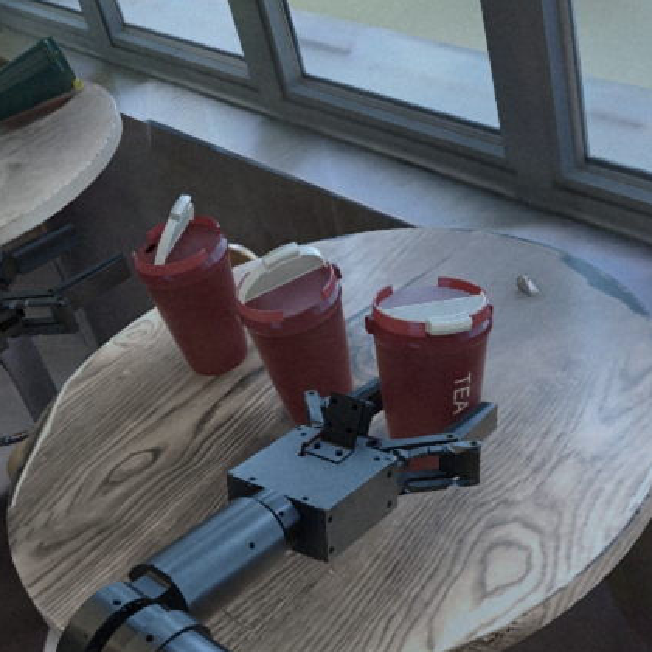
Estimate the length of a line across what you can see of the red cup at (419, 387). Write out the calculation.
Actual span: about 7.4 cm
Edges: (380, 389), (482, 386)
Span in pixels = sqrt((482 - 380)^2 + (389 - 386)^2) = 102 px
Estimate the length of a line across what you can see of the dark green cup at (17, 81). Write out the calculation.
Actual span: about 7.2 cm
Edges: (6, 63), (32, 106)
Span in pixels = sqrt((32 - 6)^2 + (106 - 63)^2) = 50 px
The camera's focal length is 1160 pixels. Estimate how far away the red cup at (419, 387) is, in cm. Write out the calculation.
Distance from the camera = focal length * actual span / span in pixels = 1160 * 7.4 / 102 = 84.2 cm
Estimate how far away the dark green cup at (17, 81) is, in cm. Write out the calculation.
Distance from the camera = focal length * actual span / span in pixels = 1160 * 7.2 / 50 = 167.0 cm
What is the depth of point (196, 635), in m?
0.609
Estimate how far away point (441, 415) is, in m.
0.832
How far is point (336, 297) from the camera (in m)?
0.937
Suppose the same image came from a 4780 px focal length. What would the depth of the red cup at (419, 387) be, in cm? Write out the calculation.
Distance from the camera = focal length * actual span / span in pixels = 4780 * 7.4 / 102 = 346.8 cm
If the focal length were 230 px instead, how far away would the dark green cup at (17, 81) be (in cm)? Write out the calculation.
Distance from the camera = focal length * actual span / span in pixels = 230 * 7.2 / 50 = 33.1 cm
